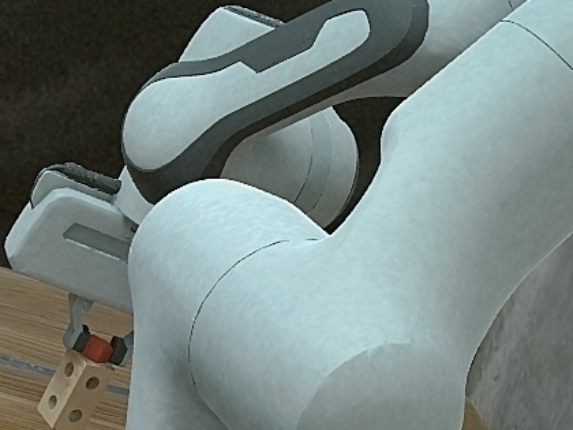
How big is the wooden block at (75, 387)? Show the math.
Physical span ≈ 6.3 cm
Edges: (54, 429), (90, 360)
Span in pixels = sqrt((90 - 54)^2 + (429 - 360)^2) = 78 px
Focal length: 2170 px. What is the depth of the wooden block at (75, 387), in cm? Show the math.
Distance from the camera = focal length * physical span / span in pixels = 2170 * 6.3 / 78 = 175.3 cm
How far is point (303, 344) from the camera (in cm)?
104.3
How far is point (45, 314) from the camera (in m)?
2.115
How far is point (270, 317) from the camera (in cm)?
106.5
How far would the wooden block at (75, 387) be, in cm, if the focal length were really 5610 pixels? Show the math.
Distance from the camera = focal length * physical span / span in pixels = 5610 * 6.3 / 78 = 453.1 cm
